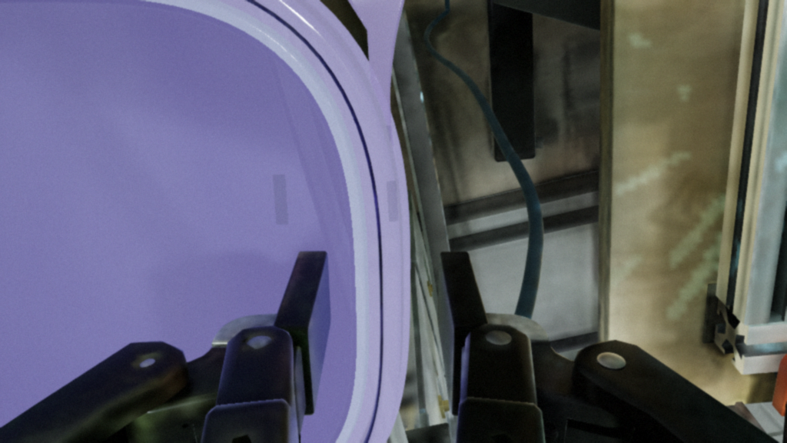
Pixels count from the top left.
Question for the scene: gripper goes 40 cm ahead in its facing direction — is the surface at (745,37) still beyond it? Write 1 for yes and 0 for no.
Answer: 0
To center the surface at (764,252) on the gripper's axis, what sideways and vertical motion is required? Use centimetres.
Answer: right by 20.8, down by 6.7
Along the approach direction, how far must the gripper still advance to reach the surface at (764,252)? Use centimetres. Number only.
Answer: 16.2
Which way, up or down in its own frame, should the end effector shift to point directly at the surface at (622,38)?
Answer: up
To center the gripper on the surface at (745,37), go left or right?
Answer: right
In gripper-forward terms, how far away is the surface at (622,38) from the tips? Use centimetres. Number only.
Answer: 19.9
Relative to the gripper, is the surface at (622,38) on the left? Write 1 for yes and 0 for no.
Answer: 0
